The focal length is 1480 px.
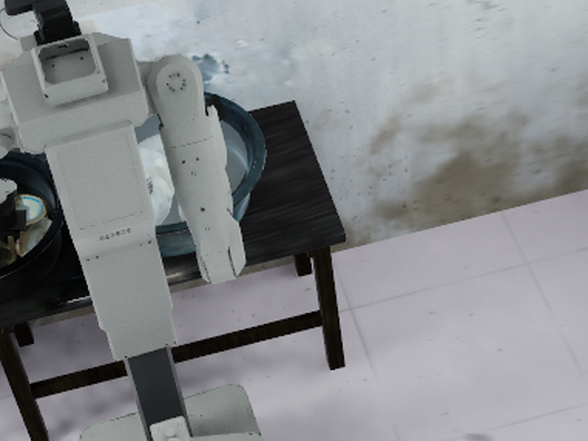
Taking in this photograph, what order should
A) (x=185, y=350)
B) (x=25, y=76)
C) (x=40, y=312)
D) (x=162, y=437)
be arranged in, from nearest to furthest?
(x=25, y=76)
(x=162, y=437)
(x=40, y=312)
(x=185, y=350)

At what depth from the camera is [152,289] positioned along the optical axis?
3.599 meters

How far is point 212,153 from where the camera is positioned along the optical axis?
3.298 metres

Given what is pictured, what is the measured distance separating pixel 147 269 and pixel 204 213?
316mm

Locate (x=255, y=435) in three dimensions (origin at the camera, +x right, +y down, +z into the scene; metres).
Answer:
(-0.105, 0.587, 4.044)

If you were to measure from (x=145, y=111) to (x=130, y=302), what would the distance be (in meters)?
0.728

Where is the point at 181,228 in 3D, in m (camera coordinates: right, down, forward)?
(-0.297, 0.022, 3.915)

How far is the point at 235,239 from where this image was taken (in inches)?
133.75

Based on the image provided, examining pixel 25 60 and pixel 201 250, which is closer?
pixel 25 60

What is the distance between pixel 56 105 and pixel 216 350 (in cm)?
162.7

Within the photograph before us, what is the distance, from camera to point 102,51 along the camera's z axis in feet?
10.027

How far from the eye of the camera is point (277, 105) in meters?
4.480

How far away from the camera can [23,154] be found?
13.830 ft

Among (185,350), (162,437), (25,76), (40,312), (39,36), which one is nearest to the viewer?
(25,76)

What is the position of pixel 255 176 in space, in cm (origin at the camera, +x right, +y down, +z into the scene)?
(-10.5, -11.9, 402.6)

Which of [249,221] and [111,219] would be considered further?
[249,221]

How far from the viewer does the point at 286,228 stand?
13.468 ft

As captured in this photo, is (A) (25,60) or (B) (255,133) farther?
(B) (255,133)

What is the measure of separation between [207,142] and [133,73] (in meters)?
0.327

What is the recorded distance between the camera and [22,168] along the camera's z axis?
421.0 cm

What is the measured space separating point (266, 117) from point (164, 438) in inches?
45.29

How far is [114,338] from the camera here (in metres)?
3.677

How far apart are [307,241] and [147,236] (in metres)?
0.723
